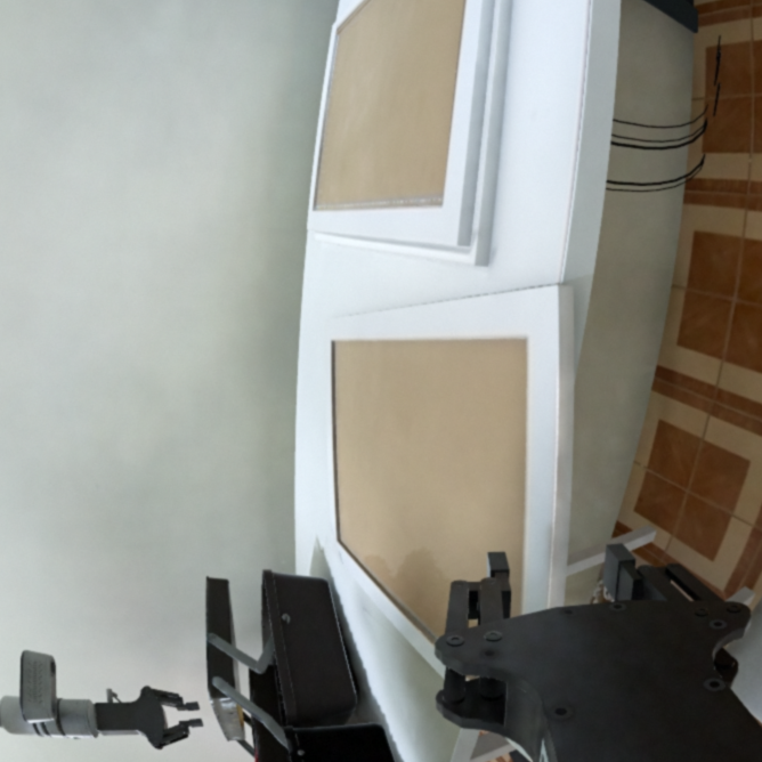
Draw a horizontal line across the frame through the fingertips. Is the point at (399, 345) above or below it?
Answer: above
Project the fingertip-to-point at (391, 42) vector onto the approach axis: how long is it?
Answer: ~147 millimeters
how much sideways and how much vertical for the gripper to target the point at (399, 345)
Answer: left by 76 millimeters, then up by 90 millimeters
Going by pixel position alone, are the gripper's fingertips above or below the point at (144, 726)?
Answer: above
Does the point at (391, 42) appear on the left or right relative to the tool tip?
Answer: left
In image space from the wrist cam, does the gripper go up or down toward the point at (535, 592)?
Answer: down
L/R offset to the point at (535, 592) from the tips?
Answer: left by 4 millimeters
